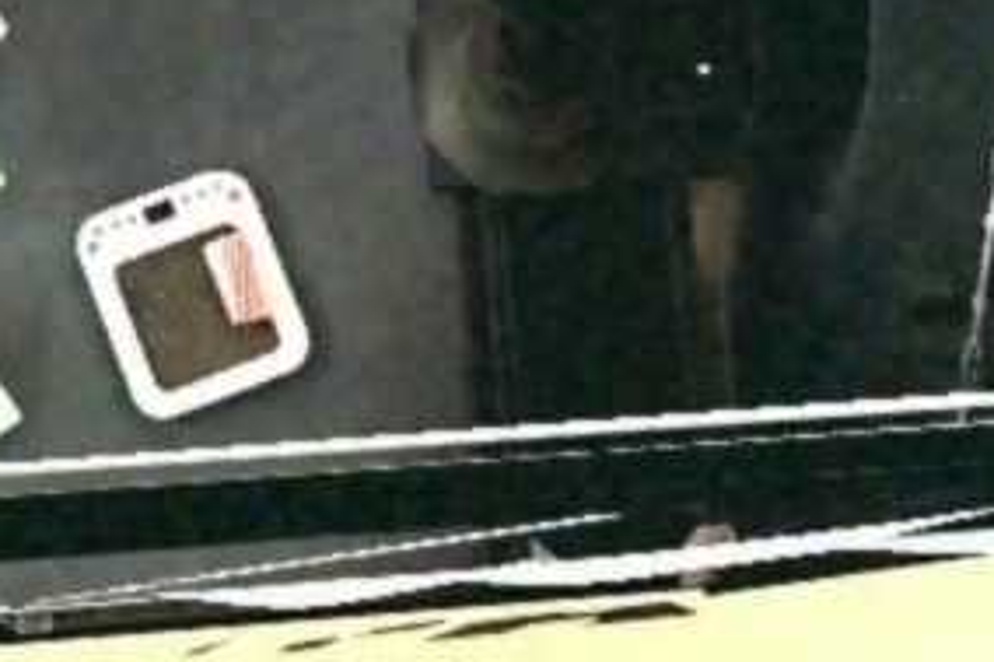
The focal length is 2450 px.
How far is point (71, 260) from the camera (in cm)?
209.2
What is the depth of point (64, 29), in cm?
213.6
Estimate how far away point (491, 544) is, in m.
2.071
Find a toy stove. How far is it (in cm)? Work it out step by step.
Location: (162, 264)
Endpoints: (154, 193), (230, 392)
Size in the image = √((230 − 154)² + (392 − 193)²) = 213 px
Actual size ≈ 18.3 cm
Distance = focal length × actual size ÷ size in the image = 2450 × 18.3 ÷ 213 = 210.5 cm
